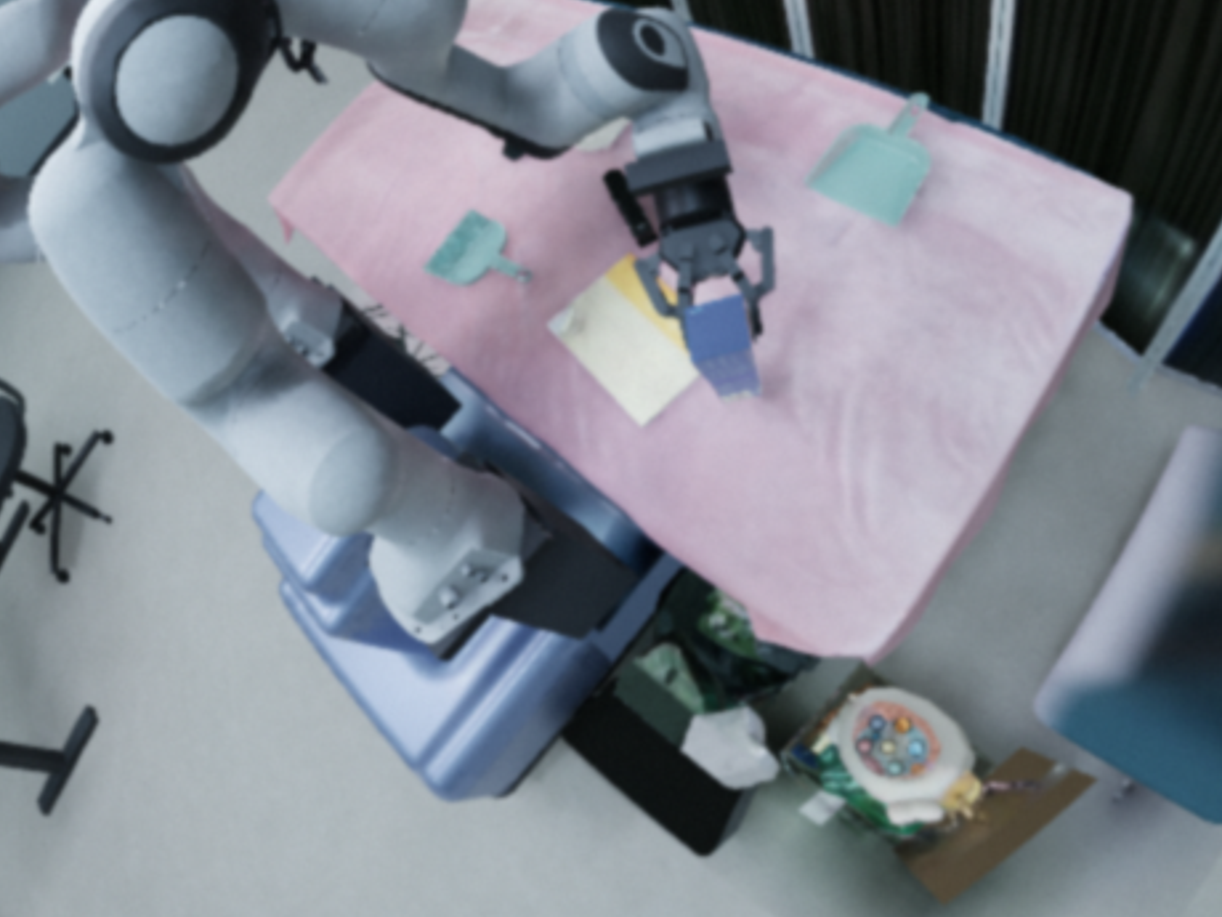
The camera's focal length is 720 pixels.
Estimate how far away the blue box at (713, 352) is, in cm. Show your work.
True size ≈ 5.7 cm
Edge pixels: (690, 358), (756, 343)
Apparent size = √((756 − 690)² + (358 − 343)²) = 68 px
Distance from the camera = focal length × true size ÷ apparent size = 720 × 5.7 ÷ 68 = 60.4 cm
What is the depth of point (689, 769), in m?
1.094
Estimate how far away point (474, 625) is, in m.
0.778
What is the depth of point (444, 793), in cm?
103.0
